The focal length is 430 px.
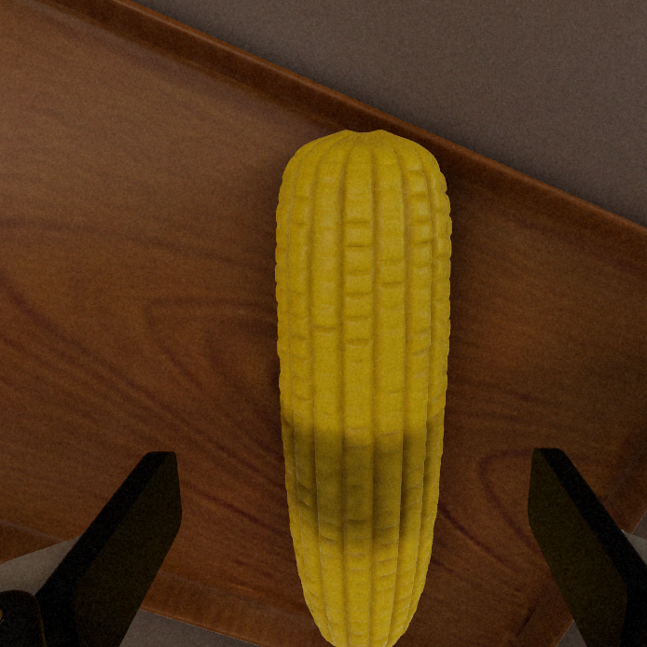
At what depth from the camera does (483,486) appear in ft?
0.60

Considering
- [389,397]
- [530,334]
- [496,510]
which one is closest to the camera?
[389,397]

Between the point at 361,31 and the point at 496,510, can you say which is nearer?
the point at 361,31

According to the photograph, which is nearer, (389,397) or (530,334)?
(389,397)

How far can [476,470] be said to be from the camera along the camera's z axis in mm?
179

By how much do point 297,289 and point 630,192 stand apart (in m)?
0.13

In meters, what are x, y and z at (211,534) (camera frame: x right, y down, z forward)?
(-0.044, 0.085, 0.201)

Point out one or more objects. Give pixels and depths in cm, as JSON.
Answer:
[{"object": "yellow corn", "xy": [342, 395], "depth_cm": 11.7}]

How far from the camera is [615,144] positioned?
135 mm

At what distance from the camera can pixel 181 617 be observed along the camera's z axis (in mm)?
202

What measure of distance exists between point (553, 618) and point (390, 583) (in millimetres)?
107

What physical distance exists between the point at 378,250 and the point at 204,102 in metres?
0.09

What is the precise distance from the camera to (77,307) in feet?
0.56

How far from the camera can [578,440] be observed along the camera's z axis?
171mm

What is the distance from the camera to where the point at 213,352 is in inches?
6.72

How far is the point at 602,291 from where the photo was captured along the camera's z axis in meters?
0.15

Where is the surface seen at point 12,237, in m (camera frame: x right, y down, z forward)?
(-0.108, -0.033, 0.162)

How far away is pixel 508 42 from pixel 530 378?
4.75 inches
